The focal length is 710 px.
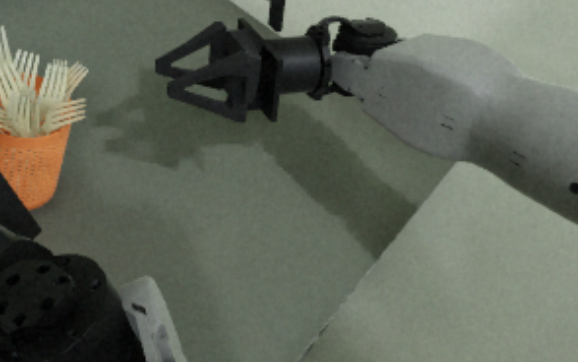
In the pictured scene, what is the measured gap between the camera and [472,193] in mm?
1041

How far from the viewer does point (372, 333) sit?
50.28 inches

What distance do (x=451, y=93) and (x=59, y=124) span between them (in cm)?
35.2

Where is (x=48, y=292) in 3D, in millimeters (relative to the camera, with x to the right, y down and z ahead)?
(-102, 47, 296)

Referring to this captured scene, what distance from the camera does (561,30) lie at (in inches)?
34.59

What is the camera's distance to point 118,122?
2.774 ft

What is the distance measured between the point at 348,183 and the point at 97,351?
637 mm

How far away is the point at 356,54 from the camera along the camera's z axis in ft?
2.412

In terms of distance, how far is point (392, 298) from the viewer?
3.983ft

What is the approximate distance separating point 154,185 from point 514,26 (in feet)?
1.588

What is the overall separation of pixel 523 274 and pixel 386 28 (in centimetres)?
48.1

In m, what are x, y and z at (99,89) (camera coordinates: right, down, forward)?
(-0.234, -0.112, 0.875)

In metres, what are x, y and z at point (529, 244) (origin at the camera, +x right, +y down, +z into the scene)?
(0.341, 0.092, 1.028)

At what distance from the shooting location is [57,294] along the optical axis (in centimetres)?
29.4

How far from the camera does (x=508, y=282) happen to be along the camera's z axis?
1075 mm

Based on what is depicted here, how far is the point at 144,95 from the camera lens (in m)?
0.896
